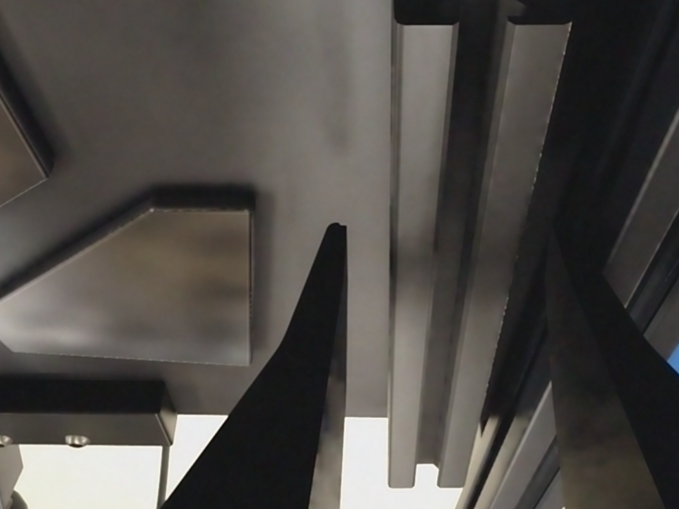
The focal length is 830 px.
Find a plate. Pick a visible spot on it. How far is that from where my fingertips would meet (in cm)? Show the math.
Where the fingertips would meet: at (447, 251), depth ≈ 13.6 cm
Plate: at (116, 306), depth ≈ 17.1 cm
Forward = object depth - fingertip depth = 17.1 - 13.6 = 3.5 cm
Right of the fingertips ≈ -6.6 cm
Down from the fingertips ≈ 1.6 cm
Straight-line distance = sqrt(forward^2 + right^2 + down^2) = sqrt(3.5^2 + (-6.6)^2 + 1.6^2) = 7.6 cm
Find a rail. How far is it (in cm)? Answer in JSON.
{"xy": [453, 7], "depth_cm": 9.4}
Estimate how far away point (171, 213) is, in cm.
14.6
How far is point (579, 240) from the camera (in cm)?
12.8
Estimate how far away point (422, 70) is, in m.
0.09
